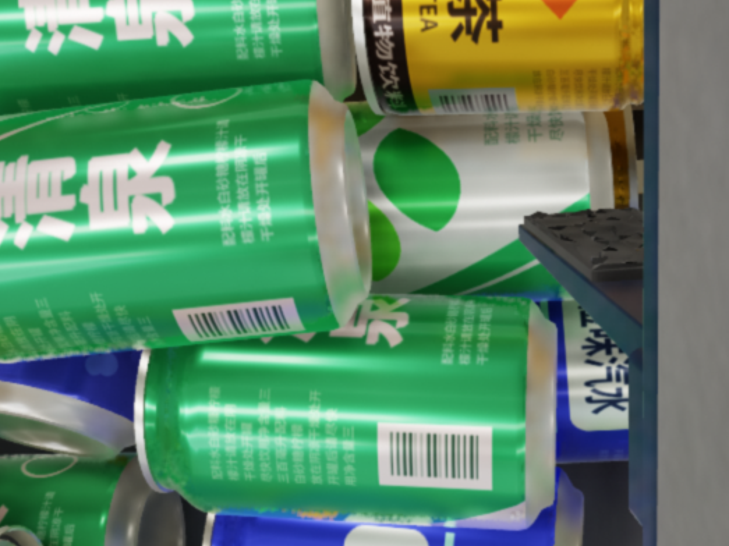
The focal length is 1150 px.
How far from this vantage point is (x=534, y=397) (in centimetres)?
30.1

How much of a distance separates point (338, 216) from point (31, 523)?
0.533ft

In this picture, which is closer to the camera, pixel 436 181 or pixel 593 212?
pixel 593 212

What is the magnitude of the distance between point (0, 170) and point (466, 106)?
0.126 metres

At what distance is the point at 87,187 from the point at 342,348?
3.19 inches

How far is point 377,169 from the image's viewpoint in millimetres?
335

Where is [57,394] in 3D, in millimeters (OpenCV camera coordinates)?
(-88, 35, 333)

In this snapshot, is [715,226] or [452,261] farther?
[452,261]

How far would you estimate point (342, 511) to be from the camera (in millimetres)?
320

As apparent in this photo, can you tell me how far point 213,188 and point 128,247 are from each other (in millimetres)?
25

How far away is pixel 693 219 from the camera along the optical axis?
5.08 inches

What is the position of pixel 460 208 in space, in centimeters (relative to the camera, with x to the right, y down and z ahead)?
(2.8, -1.9, 33.1)

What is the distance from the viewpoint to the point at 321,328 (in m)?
0.294

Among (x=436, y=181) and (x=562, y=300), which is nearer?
(x=436, y=181)

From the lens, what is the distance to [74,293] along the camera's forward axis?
0.920ft

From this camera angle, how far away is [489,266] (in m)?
0.337

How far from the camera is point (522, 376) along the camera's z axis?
11.84 inches
